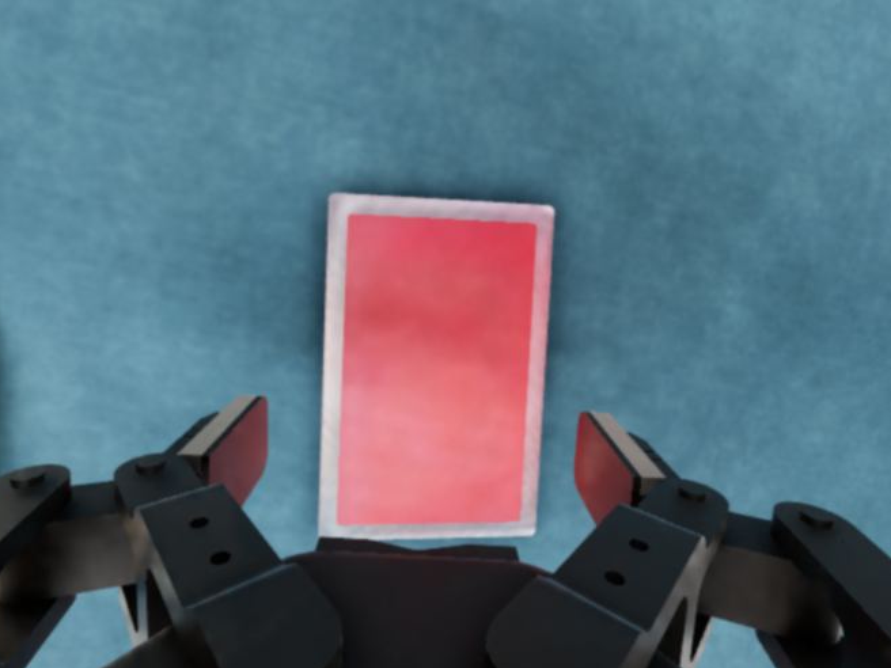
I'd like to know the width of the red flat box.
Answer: 8.1 centimeters
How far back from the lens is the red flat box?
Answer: 18.3 centimeters
